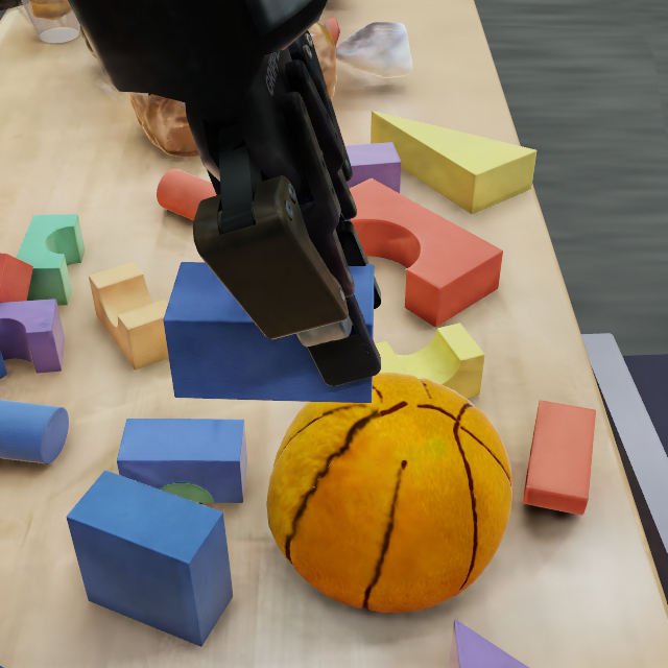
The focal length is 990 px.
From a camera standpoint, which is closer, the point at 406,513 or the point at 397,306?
the point at 406,513

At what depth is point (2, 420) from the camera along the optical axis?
62.8 cm

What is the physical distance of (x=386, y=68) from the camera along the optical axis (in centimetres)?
103.2

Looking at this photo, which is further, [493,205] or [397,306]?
[493,205]

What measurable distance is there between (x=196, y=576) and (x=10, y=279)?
1.045 feet

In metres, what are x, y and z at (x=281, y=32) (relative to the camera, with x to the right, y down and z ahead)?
(-0.014, -0.083, 0.271)

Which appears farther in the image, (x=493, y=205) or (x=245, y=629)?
(x=493, y=205)

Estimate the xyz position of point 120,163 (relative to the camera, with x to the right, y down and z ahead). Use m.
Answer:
(-0.205, -0.164, 0.948)

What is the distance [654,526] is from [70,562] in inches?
16.21

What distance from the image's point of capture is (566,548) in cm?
59.4

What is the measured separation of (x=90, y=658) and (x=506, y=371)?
349mm

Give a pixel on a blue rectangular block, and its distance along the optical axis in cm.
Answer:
[175,562], 49.8 cm

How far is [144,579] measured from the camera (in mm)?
522

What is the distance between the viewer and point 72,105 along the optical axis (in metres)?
1.040

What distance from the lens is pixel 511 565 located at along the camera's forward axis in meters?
0.584

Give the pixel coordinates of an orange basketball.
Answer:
(415, 459)

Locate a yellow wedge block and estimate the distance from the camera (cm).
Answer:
(435, 151), 88.6 cm

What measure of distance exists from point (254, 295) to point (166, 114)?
0.673 metres

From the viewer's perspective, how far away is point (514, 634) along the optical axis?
0.548m

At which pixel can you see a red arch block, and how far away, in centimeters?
(389, 228), 80.4 centimeters

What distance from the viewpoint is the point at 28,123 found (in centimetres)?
101.0
